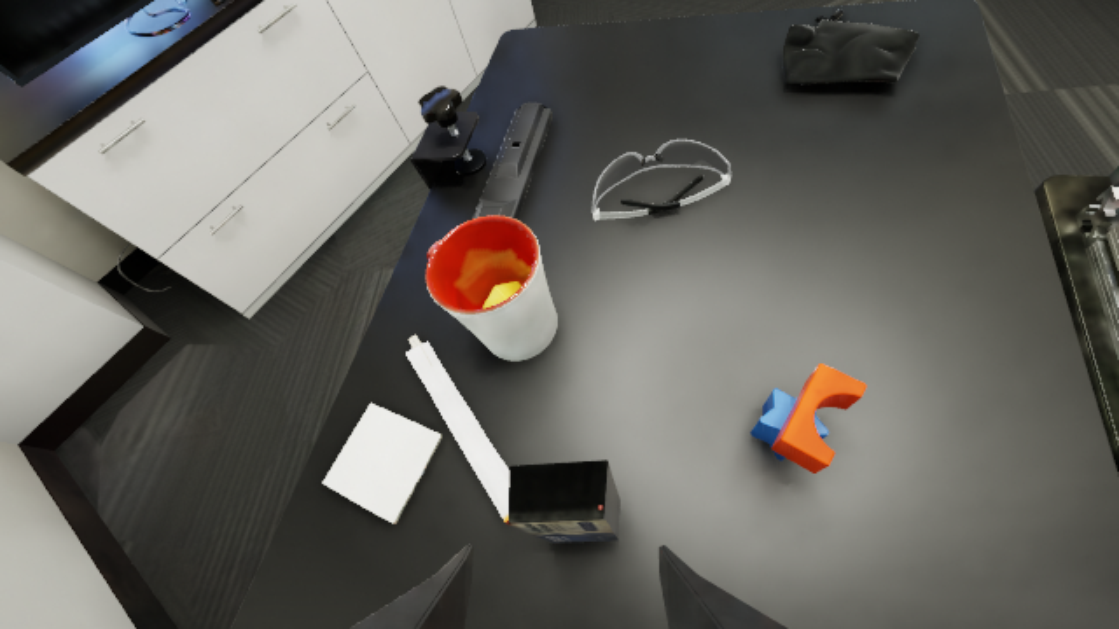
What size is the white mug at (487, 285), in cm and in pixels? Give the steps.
Real size ≈ 12.6 cm
Edges: (470, 220), (507, 359)
Apparent size = sqrt((507 - 470)^2 + (359 - 220)^2) = 144 px
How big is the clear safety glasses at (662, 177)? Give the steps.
Real size ≈ 13.8 cm
Edges: (593, 197), (727, 159)
Apparent size = sqrt((727 - 593)^2 + (197 - 159)^2) = 139 px
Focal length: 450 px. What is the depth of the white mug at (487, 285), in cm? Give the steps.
Depth = focal length * real size / apparent size = 450 * 12.6 / 144 = 39.4 cm
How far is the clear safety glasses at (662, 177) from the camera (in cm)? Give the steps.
Depth = focal length * real size / apparent size = 450 * 13.8 / 139 = 44.7 cm
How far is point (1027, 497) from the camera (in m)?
0.296
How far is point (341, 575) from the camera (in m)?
0.358
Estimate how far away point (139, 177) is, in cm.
122.0
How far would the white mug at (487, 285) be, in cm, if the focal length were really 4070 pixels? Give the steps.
Depth = focal length * real size / apparent size = 4070 * 12.6 / 144 = 356.1 cm
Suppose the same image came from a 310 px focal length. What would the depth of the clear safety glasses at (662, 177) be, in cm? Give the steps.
Depth = focal length * real size / apparent size = 310 * 13.8 / 139 = 30.8 cm
